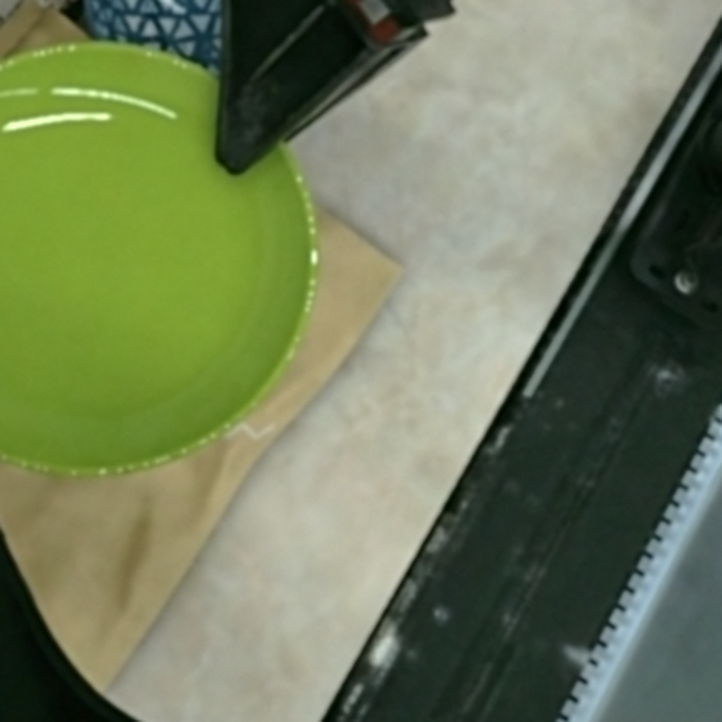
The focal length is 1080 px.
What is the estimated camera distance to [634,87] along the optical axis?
655 mm

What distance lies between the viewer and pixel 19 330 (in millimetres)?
383

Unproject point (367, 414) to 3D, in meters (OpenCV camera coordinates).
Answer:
(0.004, 0.028, 0.623)

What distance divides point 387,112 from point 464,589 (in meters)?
0.278

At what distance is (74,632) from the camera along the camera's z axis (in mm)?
584

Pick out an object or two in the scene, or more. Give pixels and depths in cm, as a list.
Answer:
- bright green plate (95, 239): 39.0 cm

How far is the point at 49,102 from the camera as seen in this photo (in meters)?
0.387

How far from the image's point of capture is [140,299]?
1.280ft

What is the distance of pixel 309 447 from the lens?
618 mm

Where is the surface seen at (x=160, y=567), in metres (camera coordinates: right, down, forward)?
(-0.104, 0.106, 0.589)

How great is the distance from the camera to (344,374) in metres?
0.622

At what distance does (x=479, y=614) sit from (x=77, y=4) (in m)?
0.414

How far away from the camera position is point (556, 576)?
24.98 inches

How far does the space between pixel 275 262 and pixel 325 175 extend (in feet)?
0.802

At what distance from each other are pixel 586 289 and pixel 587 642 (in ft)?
0.662
